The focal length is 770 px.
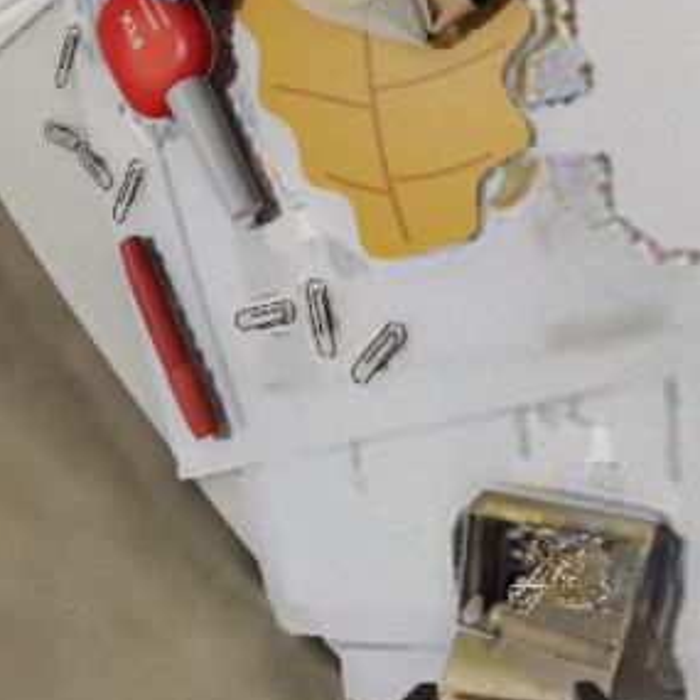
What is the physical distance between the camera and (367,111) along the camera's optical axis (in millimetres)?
197

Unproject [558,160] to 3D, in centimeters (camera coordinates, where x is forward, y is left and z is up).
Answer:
(17.7, -4.8, 4.6)

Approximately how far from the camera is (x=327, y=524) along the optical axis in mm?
237

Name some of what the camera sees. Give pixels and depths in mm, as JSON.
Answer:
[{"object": "correction fluid bottle", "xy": [143, 30], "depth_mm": 217}]

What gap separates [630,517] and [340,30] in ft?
0.49

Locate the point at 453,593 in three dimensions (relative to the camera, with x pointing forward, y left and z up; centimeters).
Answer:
(22.0, -3.0, -7.2)

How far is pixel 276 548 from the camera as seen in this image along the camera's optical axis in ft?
0.82

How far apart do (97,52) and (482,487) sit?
19.1 centimetres

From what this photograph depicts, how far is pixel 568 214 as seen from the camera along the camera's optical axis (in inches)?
7.03

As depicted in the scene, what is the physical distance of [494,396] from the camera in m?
0.20

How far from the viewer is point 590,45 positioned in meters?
0.17

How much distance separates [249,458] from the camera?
24.6 centimetres

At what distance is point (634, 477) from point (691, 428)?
0.066 feet

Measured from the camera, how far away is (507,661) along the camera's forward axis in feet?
0.63

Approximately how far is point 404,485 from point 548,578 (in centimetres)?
4.9
